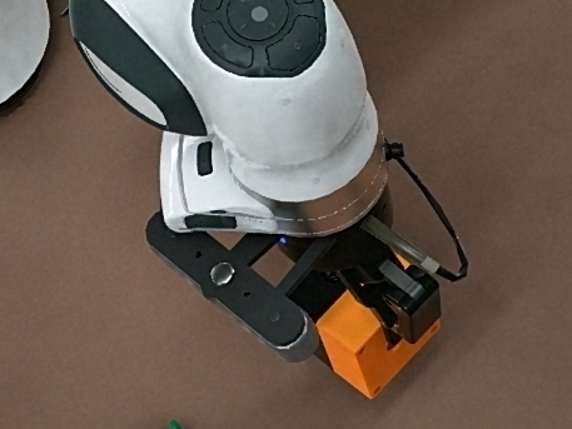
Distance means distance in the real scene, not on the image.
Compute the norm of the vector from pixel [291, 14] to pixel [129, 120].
0.56 meters
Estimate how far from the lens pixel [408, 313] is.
1.46 meters
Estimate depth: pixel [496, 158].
1.74 meters
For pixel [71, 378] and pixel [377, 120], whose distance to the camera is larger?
Pixel [71, 378]
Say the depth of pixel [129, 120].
1.81 meters
